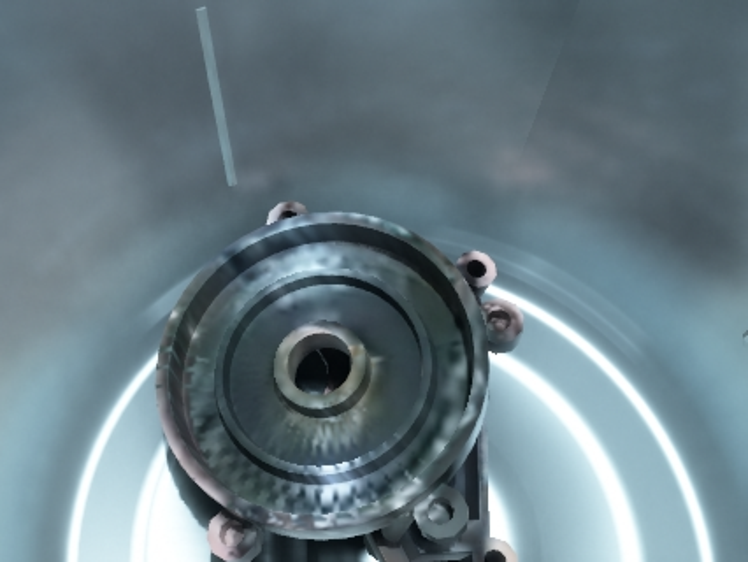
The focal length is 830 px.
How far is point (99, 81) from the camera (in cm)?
13.2
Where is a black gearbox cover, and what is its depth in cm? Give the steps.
Position in the image: (290, 288)
Opposite edges: (284, 535), (376, 218)
Size in pixels = sqrt((376 - 284)**2 + (535 - 218)**2) = 330 px
Actual size ~ 5.8 cm
Depth = focal length * actual size / size in pixels = 830 * 5.8 / 330 = 14.6 cm
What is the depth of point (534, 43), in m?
0.14
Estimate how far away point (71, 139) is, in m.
0.13
